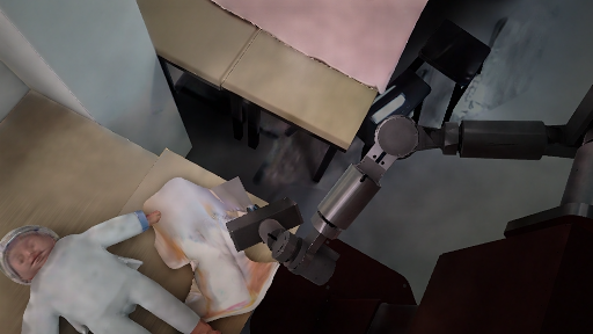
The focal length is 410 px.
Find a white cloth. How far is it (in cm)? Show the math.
Location: (228, 283)
Edges: (183, 178), (242, 313)
Size in the image = sqrt((242 - 183)**2 + (313 - 178)**2) = 147 px
Real size ~ 35.5 cm
Depth = focal length * real size / size in the image = 410 * 35.5 / 147 = 99.0 cm
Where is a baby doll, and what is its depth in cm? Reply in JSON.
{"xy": [86, 281], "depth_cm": 84.4}
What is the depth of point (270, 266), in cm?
96.1
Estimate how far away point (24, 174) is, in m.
1.002
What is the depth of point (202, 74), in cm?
114.6
